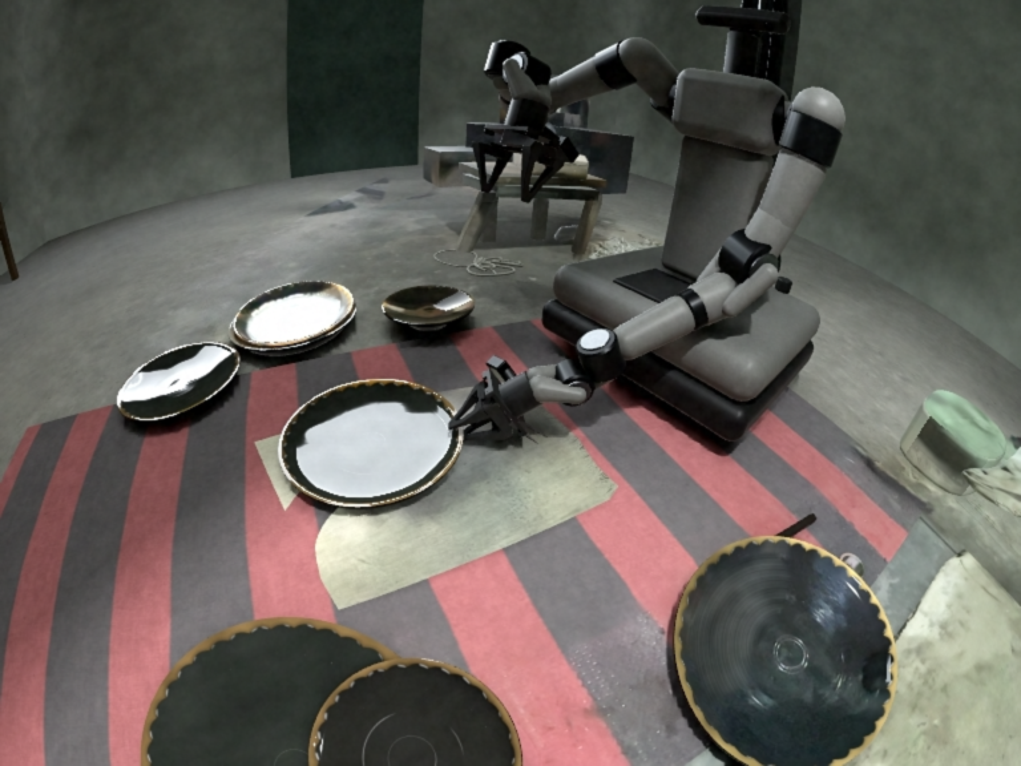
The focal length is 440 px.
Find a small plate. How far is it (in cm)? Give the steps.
Position in the image: (431, 299)
Opposite edges: (381, 305), (474, 305)
Apparent size = 474 - 381 = 93 px
True size: about 21.6 cm
Depth = focal length * true size / apparent size = 440 * 21.6 / 93 = 102.2 cm
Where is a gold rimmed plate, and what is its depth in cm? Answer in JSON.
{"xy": [362, 458], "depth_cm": 65.3}
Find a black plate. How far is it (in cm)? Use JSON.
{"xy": [786, 613], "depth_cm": 45.4}
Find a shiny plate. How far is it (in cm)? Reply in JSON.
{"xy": [317, 317], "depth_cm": 100.9}
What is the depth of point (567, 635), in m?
0.453
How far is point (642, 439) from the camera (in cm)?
74.6
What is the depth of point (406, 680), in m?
0.364
